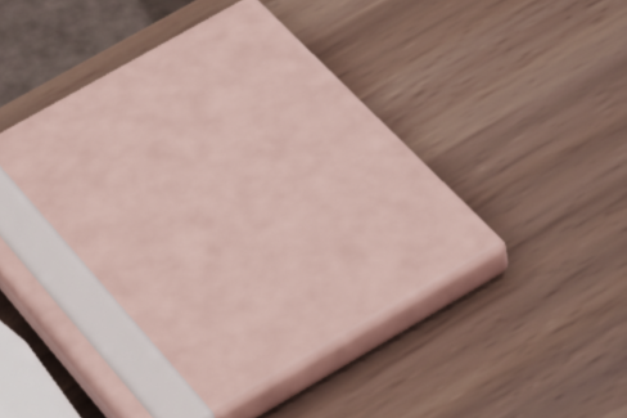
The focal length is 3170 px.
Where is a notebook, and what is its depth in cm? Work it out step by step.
Pixel: (283, 242)
Edge pixels: (33, 328), (381, 122)
Size in pixels = sqrt((381 - 33)**2 + (328 - 122)**2) = 404 px
Physical size ~ 7.5 cm
Depth = focal length * physical size / size in pixels = 3170 * 7.5 / 404 = 58.8 cm
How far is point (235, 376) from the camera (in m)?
0.546
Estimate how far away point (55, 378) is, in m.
0.564
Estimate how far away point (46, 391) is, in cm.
53.7
